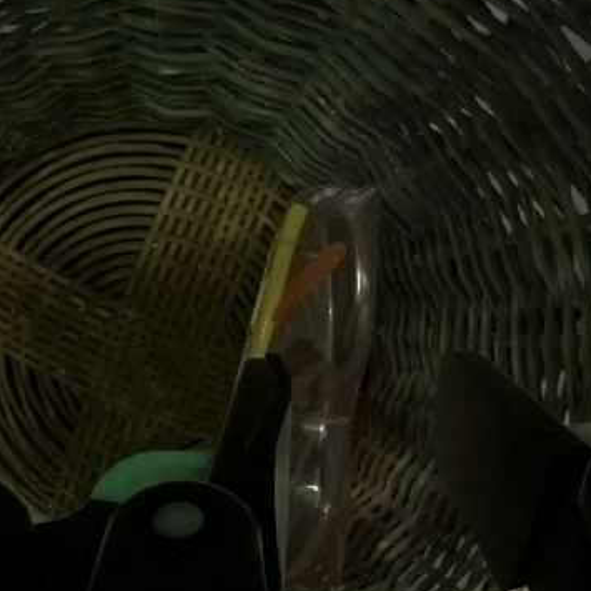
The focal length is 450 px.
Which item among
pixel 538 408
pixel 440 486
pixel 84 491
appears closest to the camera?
pixel 538 408

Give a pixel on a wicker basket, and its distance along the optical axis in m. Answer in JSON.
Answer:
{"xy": [82, 337], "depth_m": 0.150}

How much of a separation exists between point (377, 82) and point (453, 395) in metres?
0.070

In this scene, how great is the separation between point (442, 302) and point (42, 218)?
141 millimetres

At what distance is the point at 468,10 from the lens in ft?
0.205

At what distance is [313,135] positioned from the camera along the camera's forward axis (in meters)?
0.129

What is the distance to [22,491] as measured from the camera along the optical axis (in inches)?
5.87

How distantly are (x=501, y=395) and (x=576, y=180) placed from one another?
5.2 cm

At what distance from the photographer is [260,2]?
0.082m

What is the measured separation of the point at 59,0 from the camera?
7.9cm

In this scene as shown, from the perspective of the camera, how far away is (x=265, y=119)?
0.439 ft

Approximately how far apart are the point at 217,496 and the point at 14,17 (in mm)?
116

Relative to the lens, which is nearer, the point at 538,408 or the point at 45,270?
the point at 538,408

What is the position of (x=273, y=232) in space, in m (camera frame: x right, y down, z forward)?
(-0.008, -0.024, 0.171)

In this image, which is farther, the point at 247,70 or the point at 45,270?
the point at 45,270

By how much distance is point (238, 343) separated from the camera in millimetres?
166

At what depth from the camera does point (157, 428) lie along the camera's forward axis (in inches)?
6.27

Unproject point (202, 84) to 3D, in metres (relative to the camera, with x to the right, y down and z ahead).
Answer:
(-0.029, -0.064, 0.125)
